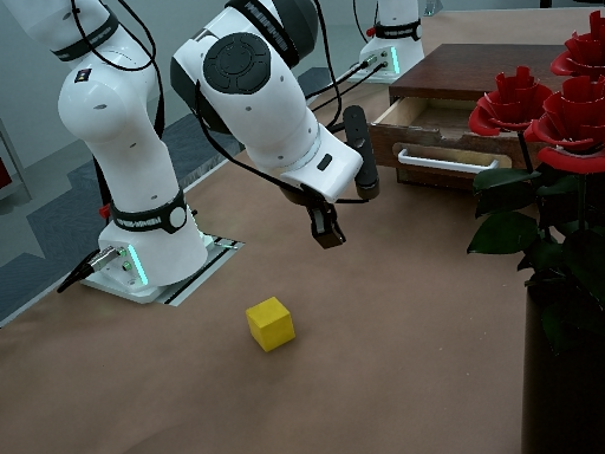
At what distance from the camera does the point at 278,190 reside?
4.260ft

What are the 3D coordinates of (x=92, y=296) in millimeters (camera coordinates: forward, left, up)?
(1074, 377, -124)

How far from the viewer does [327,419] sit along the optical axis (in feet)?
2.474

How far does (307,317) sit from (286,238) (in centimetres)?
23.9

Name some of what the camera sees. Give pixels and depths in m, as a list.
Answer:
- yellow block (275, 324): 0.859 m
- rose bouquet (576, 214): 0.450 m

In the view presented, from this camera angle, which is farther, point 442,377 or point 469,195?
point 469,195

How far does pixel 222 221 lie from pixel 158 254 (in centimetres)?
23.4

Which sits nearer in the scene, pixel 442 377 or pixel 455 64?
pixel 442 377

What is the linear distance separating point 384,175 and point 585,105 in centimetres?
92.6

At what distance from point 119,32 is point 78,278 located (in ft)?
1.360

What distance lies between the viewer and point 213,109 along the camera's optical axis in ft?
2.074

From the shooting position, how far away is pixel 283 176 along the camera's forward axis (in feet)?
2.219

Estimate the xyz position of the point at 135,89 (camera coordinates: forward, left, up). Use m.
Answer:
(0.859, 0.240, 0.198)

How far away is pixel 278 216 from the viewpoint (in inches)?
47.38

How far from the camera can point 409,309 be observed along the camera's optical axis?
35.58 inches

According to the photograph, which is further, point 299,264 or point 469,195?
point 469,195

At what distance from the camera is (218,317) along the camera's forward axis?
963 mm

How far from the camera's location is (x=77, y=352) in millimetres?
947
